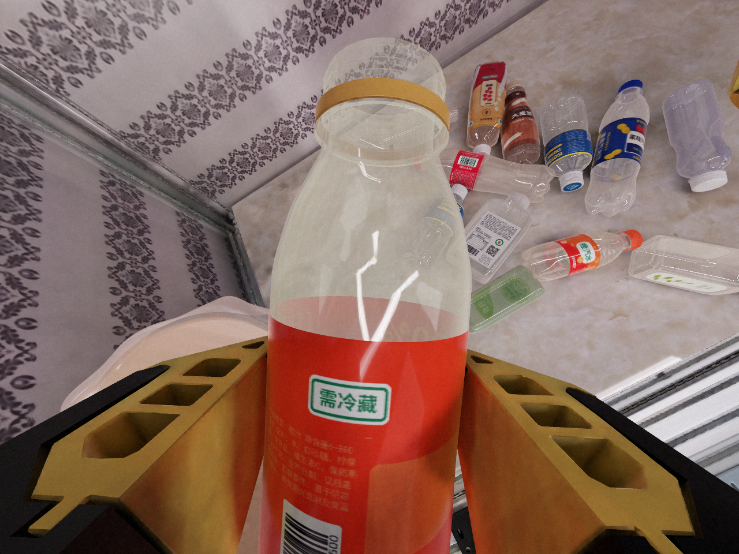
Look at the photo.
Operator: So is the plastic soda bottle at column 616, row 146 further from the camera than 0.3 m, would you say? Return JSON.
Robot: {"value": true}
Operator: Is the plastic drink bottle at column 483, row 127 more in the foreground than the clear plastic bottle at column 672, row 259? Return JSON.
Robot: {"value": false}
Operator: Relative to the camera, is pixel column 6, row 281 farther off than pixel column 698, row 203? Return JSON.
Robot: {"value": false}
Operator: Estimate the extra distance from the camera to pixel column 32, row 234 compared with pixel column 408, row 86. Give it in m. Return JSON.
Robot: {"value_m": 0.234}
